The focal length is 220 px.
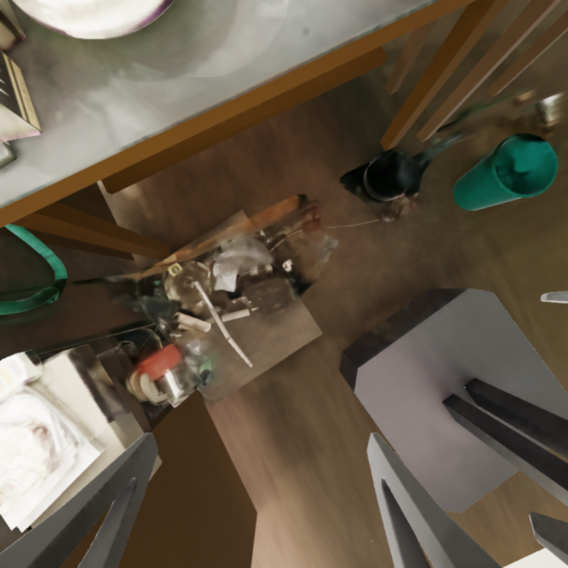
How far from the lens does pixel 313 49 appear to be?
25.1 cm

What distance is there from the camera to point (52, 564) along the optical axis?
0.192 feet

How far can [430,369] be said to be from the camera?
0.771 meters

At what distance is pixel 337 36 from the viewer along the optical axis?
0.825ft

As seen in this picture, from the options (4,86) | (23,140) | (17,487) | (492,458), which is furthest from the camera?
(492,458)

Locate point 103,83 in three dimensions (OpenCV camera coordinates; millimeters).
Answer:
(-204, -226, 250)

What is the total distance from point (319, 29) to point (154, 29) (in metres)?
0.188

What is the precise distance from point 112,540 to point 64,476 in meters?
0.434

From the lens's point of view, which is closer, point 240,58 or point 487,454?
point 240,58

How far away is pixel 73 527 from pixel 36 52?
0.440 metres

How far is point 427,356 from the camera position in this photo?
2.533 ft

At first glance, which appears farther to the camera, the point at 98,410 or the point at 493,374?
the point at 493,374

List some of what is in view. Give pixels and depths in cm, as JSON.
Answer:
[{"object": "papers", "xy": [64, 456], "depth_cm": 33.5}]

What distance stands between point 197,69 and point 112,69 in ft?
0.319

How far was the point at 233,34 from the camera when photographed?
251 millimetres

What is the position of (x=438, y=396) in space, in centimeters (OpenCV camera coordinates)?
(53.9, 39.2, 76.8)

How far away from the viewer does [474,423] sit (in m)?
0.640

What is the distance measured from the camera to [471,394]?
756mm
